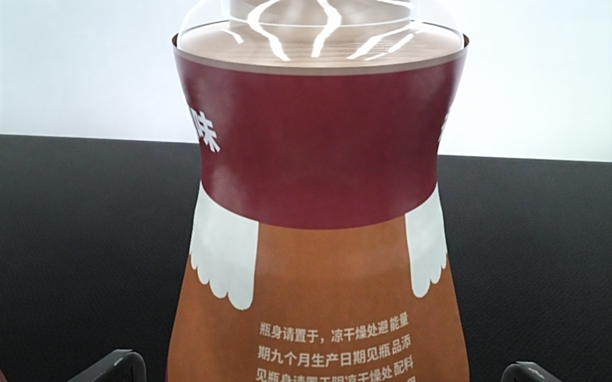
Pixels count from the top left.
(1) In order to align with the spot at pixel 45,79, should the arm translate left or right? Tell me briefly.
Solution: My answer: left.
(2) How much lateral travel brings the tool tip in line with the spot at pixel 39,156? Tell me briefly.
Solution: Estimate: 220 millimetres to the left.
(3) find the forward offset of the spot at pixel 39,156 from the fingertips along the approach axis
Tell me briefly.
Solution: Approximately 272 millimetres.
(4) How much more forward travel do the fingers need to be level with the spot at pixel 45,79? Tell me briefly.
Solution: Approximately 312 millimetres.
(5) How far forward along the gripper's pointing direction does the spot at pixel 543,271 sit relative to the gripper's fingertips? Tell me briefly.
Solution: Approx. 137 millimetres.
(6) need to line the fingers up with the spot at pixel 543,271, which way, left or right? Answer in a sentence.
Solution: Pretty sure it's right.
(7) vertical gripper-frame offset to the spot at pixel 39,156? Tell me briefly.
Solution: 16 millimetres up relative to the gripper axis.
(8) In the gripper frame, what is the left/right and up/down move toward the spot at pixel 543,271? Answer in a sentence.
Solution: Shift 113 millimetres to the right and 22 millimetres down.
